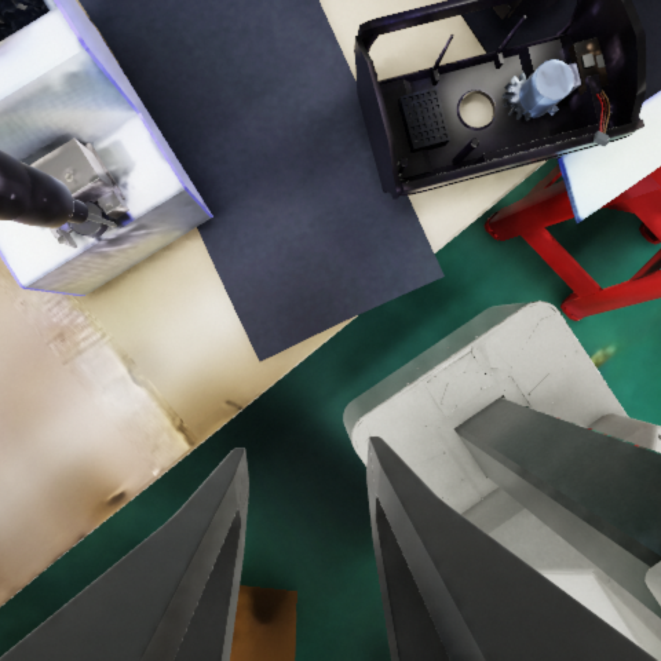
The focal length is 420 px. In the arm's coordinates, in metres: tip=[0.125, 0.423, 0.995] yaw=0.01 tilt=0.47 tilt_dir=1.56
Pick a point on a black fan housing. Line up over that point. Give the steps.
Black fan housing: at (554, 120)
Where the gripper would land: (305, 341)
Error right in the picture ≈ 0.202 m
Error up in the picture ≈ 0.198 m
Picture right, in the arm's axes = (cos(yaw), sin(yaw)) = (cos(0.01), sin(0.01)) = (1.000, 0.010)
Picture up, in the arm's axes = (-sin(yaw), cos(yaw)) = (-0.010, 1.000)
Move = error right × picture right + error up × picture up = 0.202 × (1.000, 0.010) + 0.198 × (-0.010, 1.000) = (0.200, 0.200) m
Target = tip + move = (0.125, 0.423) + (0.200, 0.200) = (0.325, 0.623) m
Distance to move = √(0.200² + 0.200²) = 0.283 m
Lined up to begin with (within 0.02 m)? 0.283 ≥ 0.02, so no
